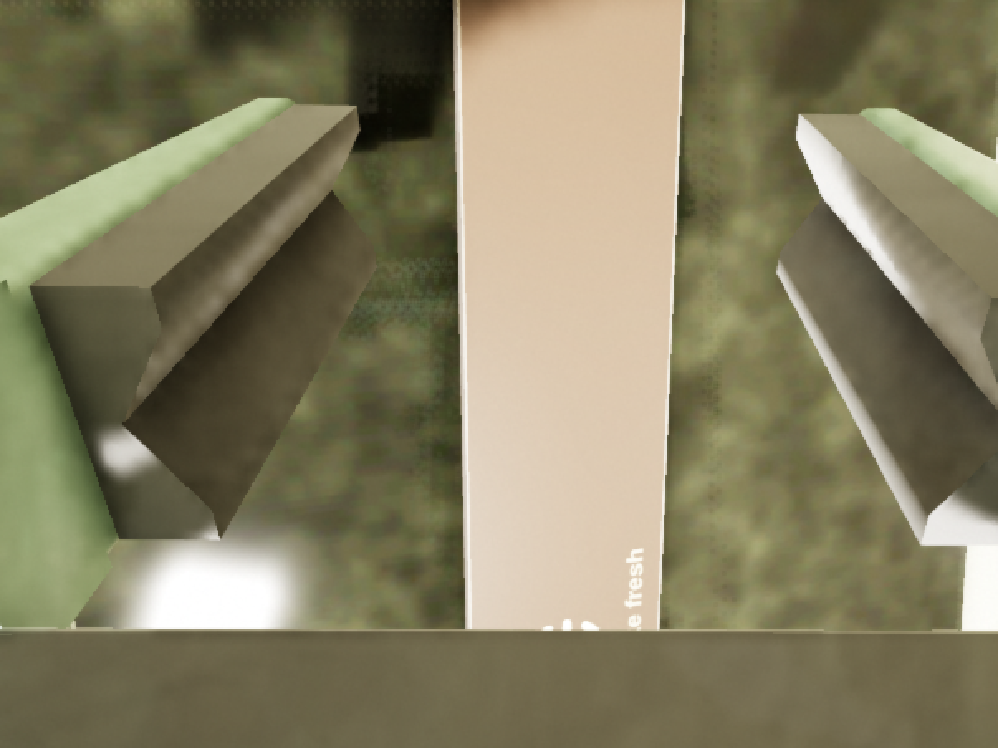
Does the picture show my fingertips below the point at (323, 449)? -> No
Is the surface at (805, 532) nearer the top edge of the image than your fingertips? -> No
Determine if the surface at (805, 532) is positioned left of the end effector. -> No
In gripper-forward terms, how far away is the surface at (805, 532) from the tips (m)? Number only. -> 0.02
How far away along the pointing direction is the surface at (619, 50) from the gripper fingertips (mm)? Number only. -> 12
